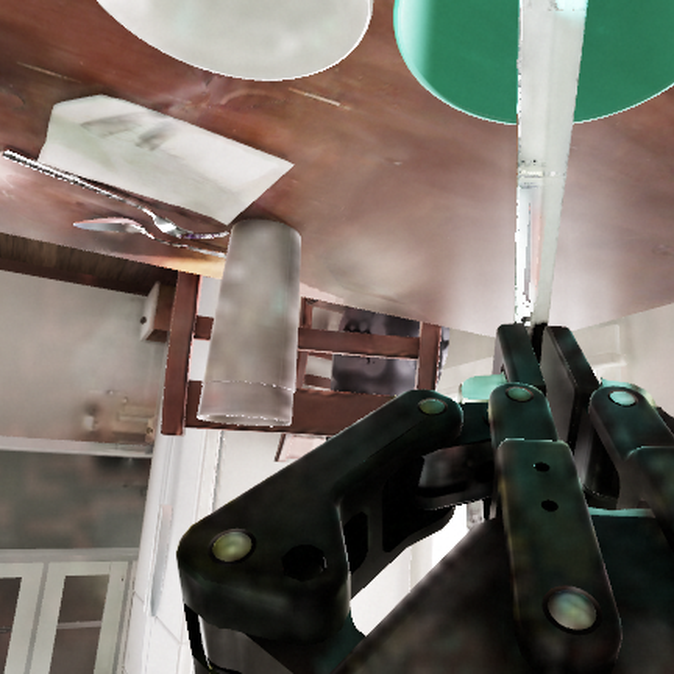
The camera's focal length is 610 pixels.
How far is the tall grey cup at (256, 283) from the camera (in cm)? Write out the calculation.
Real size ≈ 16.4 cm
Endpoints: (248, 381), (262, 220)
Size in pixels = sqrt((262 - 248)^2 + (381 - 220)^2) = 162 px
Depth = focal length * real size / size in pixels = 610 * 16.4 / 162 = 61.8 cm
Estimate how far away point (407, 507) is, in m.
0.123
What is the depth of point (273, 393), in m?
0.577
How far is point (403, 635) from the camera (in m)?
0.074
